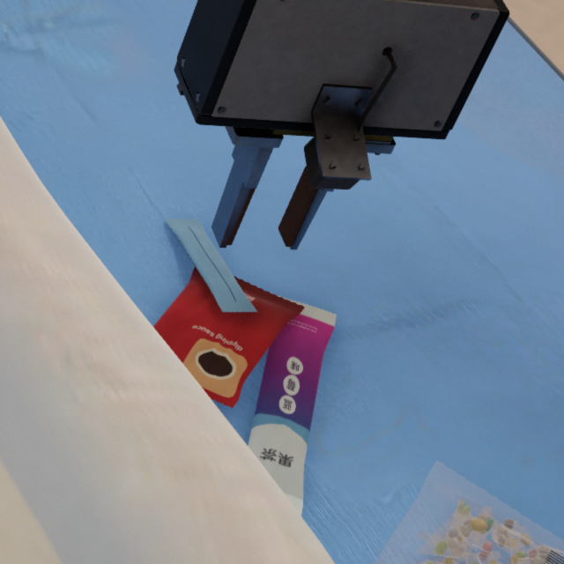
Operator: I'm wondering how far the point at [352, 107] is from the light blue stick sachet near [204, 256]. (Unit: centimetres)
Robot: Around 16.0 cm
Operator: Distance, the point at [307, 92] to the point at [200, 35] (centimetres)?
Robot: Around 5.9 cm
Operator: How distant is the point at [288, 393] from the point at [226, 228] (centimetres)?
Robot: Around 9.4 cm
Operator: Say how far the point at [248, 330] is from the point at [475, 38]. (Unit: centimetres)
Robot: Around 20.5 cm
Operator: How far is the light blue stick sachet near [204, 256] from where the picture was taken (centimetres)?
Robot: Around 104.2 cm
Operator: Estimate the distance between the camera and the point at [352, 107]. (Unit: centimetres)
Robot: Around 92.2 cm
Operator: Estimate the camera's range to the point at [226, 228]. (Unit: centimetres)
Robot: Around 98.1 cm
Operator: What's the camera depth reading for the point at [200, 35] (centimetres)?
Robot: Around 89.8 cm
